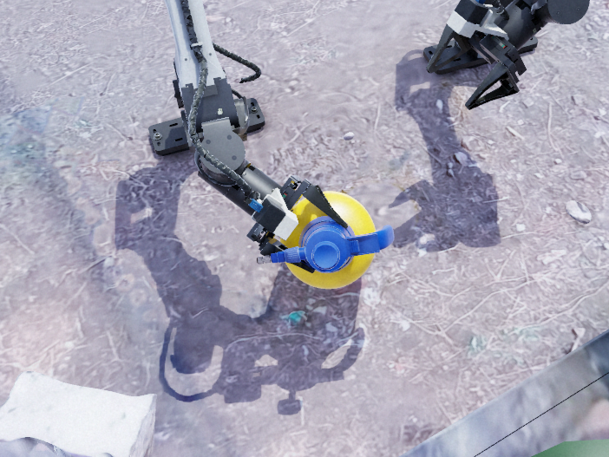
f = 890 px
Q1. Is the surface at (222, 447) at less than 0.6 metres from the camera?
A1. No.

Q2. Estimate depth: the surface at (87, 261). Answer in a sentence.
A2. It's 1.43 metres away.

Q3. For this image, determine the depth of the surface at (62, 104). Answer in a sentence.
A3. It's about 1.66 metres away.

